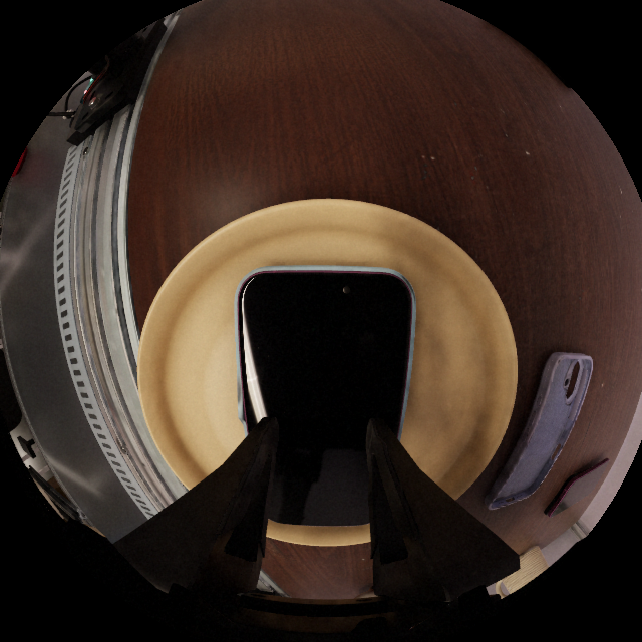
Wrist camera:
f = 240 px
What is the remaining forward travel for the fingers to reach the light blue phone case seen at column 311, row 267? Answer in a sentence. To be level with the light blue phone case seen at column 311, row 267, the gripper must still advance 0.029 m.
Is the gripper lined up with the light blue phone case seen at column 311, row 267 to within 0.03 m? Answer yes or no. no
